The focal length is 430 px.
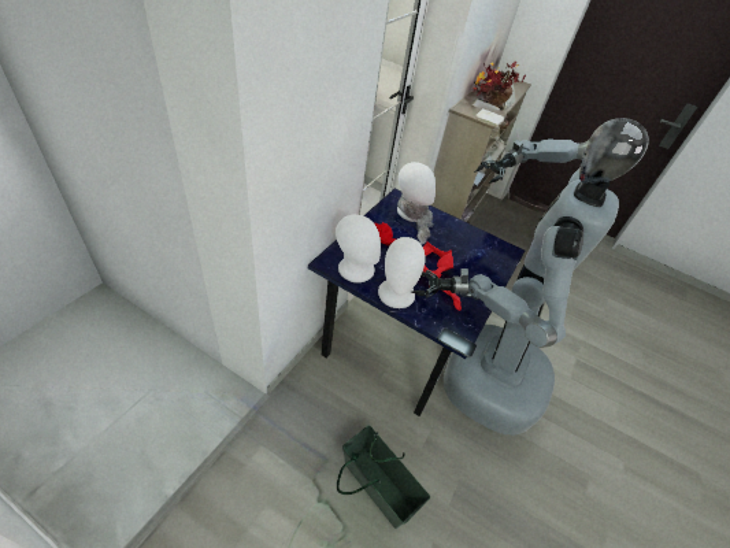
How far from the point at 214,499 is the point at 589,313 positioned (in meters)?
2.63

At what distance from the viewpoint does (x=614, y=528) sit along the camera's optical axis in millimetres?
2044

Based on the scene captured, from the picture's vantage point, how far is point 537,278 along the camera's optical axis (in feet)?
5.90

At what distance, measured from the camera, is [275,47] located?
118.9 cm

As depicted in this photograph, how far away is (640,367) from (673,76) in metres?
1.99

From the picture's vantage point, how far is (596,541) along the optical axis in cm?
199.4

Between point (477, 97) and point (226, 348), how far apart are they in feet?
7.42

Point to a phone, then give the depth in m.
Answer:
(455,341), 1.751 m

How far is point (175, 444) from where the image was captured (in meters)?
2.10

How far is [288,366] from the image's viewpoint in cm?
238.1

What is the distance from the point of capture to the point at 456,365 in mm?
2278

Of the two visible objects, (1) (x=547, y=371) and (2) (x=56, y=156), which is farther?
(1) (x=547, y=371)

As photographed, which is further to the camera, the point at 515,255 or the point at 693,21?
the point at 693,21

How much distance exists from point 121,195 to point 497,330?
2.01 meters

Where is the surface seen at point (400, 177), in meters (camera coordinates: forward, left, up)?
(2.150, -0.181, 0.485)

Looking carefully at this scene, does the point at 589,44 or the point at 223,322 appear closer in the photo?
the point at 223,322

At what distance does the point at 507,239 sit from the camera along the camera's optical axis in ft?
11.48

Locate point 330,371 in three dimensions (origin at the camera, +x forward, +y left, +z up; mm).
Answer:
(2462, 193, -559)

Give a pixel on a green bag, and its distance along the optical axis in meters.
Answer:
(362, 459), 2.139 meters

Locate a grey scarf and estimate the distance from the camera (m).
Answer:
(415,213), 2.220 m
